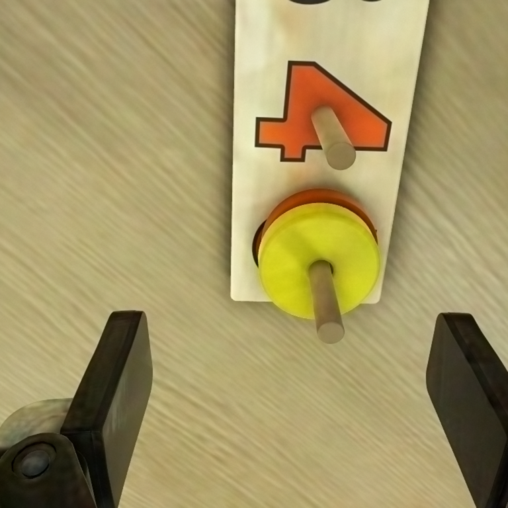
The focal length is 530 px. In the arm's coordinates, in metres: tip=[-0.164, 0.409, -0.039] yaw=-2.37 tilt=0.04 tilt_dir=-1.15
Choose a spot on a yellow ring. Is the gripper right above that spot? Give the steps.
Yellow ring: pixel (329, 227)
Where the gripper would land: (280, 261)
Error right in the image ~ 0.014 m
Error up in the image ~ 0.012 m
Image right, in the arm's axes = (cos(yaw), sin(yaw)) = (cos(-2.37), sin(-2.37)) = (-0.717, -0.697)
Image up, in the arm's axes = (-sin(yaw), cos(yaw)) = (0.697, -0.717)
Move = error right * image right + error up * image up = 0.014 * (-0.717, -0.697) + 0.012 * (0.697, -0.717) = (-0.002, -0.018) m
Target = tip + move = (-0.164, 0.409) + (-0.002, -0.018) = (-0.166, 0.391) m
Distance to move = sqrt((-0.002)**2 + (-0.018)**2) = 0.018 m
Lined up (within 0.02 m)? 0.018 < 0.02, so yes
